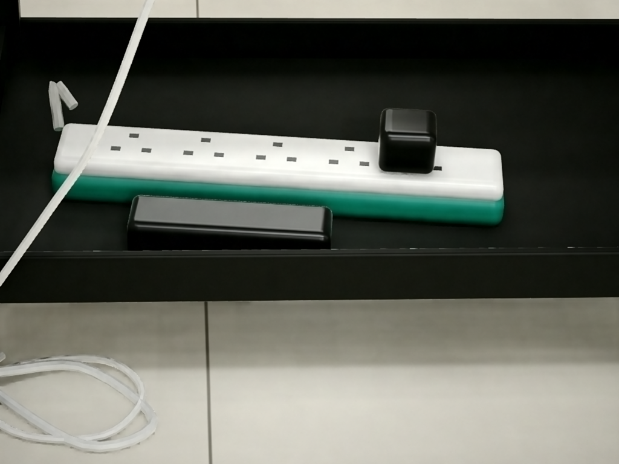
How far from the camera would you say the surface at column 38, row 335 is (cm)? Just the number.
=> 135
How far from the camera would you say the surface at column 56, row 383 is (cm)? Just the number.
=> 131
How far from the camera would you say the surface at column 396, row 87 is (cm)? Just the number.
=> 145
